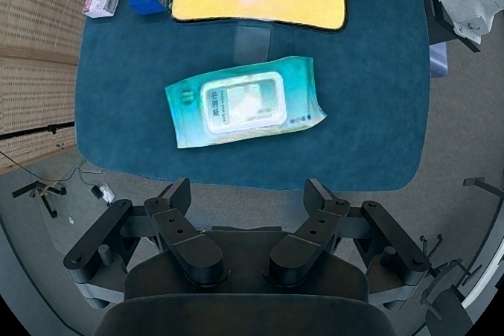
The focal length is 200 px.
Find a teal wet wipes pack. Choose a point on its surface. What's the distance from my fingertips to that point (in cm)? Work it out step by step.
Where the fingertips would meet: at (247, 188), depth ~ 15.0 cm
Teal wet wipes pack: at (209, 107), depth ~ 24.3 cm
Forward = object depth - fingertip depth = 24.3 - 15.0 = 9.3 cm
Right of the fingertips ~ -4.7 cm
Down from the fingertips ~ -7.6 cm
Straight-line distance = sqrt(forward**2 + right**2 + down**2) = sqrt(9.3**2 + (-4.7)**2 + (-7.6)**2) = 12.9 cm
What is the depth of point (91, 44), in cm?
26.8
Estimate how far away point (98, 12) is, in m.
0.234
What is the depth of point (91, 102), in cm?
28.8
